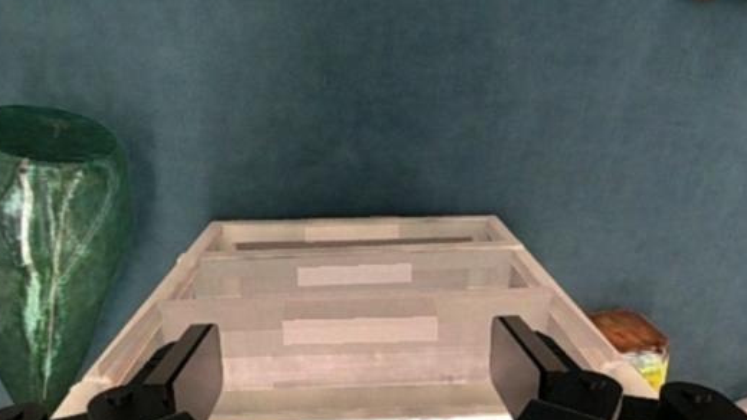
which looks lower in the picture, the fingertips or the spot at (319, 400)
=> In the picture, the spot at (319, 400) appears lower than the fingertips.
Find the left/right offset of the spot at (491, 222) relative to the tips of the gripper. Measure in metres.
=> Probably 0.100 m to the right.
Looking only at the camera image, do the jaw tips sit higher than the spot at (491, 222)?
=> No.
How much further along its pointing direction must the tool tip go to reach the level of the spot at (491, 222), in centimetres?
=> Still 20.4 cm.
